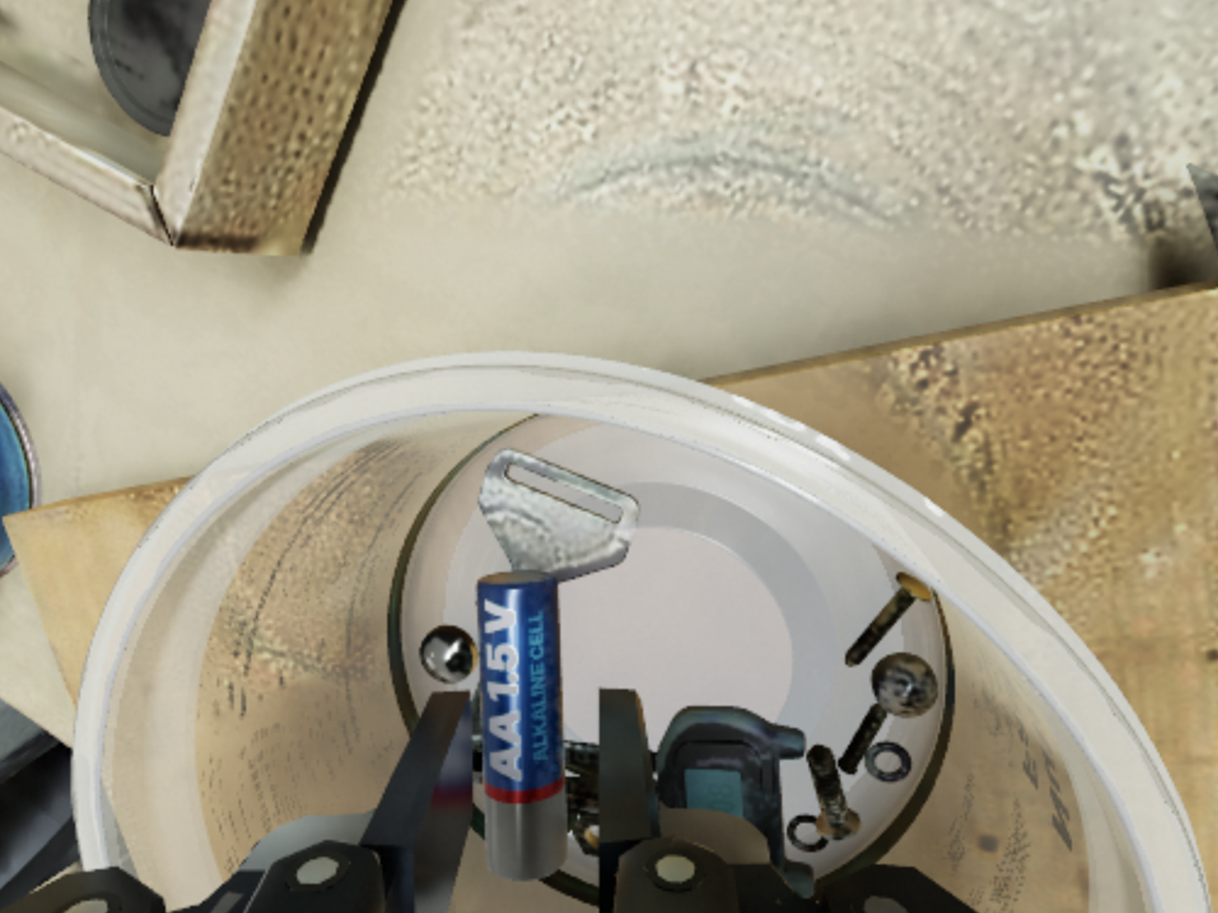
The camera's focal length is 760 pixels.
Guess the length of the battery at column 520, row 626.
~50 millimetres

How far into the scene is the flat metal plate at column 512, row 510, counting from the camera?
~136 millimetres

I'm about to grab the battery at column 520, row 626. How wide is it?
~13 millimetres

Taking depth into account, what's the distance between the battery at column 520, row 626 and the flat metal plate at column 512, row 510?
~22 millimetres

